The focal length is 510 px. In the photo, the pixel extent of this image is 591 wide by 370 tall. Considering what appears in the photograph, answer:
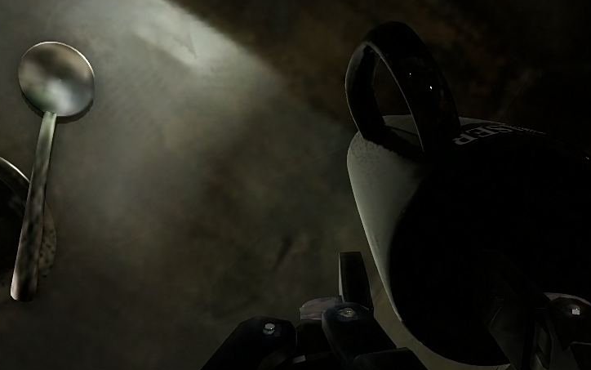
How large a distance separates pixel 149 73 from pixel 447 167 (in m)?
0.202

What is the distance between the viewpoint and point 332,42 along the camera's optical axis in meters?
0.308

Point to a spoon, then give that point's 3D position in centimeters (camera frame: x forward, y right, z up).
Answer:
(51, 66), at (29.3, -13.9, 6.8)

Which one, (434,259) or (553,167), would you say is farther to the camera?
(434,259)

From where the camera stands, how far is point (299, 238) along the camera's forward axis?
0.342 meters

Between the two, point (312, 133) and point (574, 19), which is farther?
point (312, 133)

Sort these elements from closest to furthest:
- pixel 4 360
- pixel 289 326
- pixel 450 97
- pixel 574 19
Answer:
pixel 289 326 < pixel 450 97 < pixel 574 19 < pixel 4 360

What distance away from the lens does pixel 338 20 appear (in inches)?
12.00

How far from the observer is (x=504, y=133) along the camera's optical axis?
169 mm

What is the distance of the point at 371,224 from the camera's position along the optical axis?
0.207 metres

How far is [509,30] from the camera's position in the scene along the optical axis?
0.290 meters

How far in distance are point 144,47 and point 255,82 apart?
0.220 feet

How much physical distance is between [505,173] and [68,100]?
0.800 ft

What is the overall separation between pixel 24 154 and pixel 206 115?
4.40 inches

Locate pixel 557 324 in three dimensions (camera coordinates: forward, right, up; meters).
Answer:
(0.112, 0.059, -0.031)

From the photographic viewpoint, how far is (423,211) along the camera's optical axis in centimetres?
30.1

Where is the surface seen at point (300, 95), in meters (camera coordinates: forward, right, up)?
(0.316, 0.003, 0.055)

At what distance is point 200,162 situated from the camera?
32.2cm
